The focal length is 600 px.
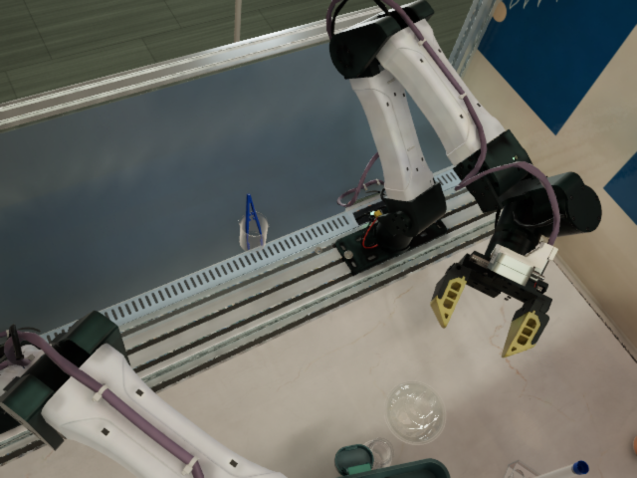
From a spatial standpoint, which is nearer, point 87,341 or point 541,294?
point 87,341

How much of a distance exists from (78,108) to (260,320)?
52.8cm

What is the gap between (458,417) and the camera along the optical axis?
0.900 metres

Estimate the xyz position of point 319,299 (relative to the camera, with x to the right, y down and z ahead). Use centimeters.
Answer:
(0.2, 9.7, 97.6)

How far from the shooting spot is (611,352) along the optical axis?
996mm

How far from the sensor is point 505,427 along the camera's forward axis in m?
0.903

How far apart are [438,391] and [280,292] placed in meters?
0.288

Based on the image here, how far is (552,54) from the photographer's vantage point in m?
1.008

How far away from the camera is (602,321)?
1051mm

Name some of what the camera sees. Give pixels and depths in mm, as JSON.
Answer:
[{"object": "green toolbox", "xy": [359, 456], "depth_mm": 749}, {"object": "clear round container", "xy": [412, 400], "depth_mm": 840}]

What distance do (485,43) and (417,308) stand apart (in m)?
0.523

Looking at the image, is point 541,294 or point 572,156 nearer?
point 541,294

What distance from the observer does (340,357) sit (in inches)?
36.33

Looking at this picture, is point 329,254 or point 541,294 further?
point 329,254

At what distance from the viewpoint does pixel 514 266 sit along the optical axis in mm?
667

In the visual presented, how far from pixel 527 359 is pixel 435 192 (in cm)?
30.9

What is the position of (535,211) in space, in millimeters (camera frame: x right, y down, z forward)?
(264, -33, 734)

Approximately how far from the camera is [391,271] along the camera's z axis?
1.032 meters
